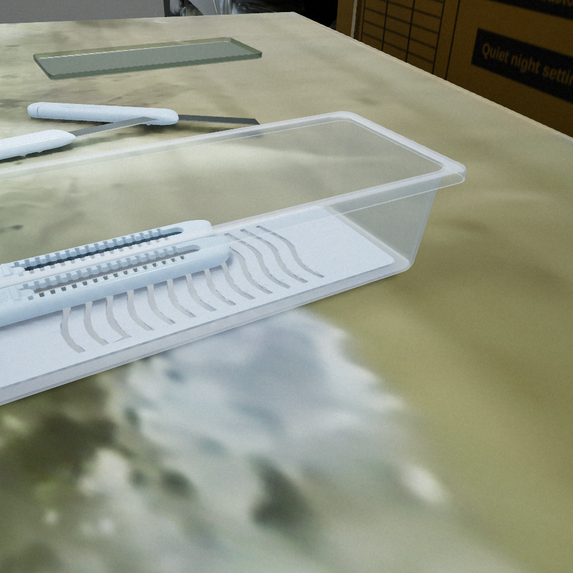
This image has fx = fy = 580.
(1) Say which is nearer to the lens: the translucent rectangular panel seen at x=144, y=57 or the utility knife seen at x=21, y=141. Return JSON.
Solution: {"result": "utility knife"}
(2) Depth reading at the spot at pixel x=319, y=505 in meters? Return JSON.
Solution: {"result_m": 0.217}
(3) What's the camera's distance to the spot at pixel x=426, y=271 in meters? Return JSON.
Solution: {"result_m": 0.357}
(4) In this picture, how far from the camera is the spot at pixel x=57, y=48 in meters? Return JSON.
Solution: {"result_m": 0.830}
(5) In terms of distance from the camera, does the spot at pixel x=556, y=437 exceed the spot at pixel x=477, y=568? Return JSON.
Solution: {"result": true}
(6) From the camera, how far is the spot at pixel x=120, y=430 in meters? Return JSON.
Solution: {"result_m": 0.245}
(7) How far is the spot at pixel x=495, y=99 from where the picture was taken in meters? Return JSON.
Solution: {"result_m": 0.754}
